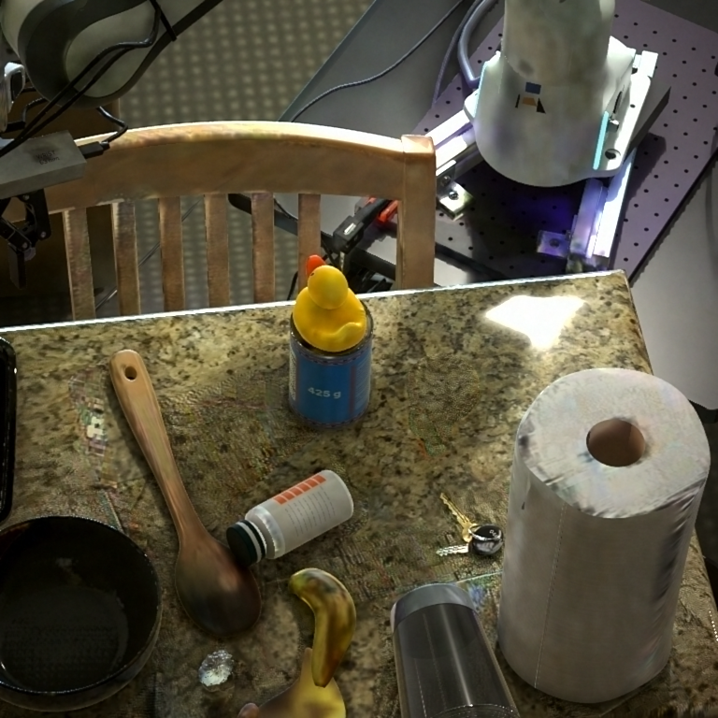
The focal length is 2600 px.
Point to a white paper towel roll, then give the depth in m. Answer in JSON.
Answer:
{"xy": [573, 481], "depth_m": 2.020}

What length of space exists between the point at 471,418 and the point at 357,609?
0.234m

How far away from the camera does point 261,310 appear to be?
247.5 centimetres

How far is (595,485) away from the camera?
2018mm

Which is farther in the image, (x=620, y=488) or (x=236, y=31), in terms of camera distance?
(x=236, y=31)

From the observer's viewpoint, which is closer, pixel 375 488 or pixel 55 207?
pixel 375 488

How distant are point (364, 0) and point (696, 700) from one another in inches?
81.27

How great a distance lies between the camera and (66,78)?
81.07 inches

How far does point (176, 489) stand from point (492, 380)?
12.63 inches

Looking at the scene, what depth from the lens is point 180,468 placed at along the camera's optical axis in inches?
92.86

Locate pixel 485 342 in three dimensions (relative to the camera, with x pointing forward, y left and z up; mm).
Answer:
(2458, -120, 15)

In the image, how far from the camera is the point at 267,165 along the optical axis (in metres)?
2.525

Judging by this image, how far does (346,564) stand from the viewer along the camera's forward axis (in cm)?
230.0

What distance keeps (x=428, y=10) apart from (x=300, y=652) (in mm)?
1047

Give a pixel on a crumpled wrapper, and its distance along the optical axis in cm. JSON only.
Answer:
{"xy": [220, 667], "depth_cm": 219.4}

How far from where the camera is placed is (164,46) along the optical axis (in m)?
2.100

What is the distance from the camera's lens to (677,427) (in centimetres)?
205.4

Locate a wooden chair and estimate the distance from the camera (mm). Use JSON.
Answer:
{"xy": [297, 161], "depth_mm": 2522}

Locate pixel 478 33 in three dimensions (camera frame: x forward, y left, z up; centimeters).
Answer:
(302.6, -13.9, 37.9)

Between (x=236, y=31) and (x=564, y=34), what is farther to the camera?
(x=236, y=31)
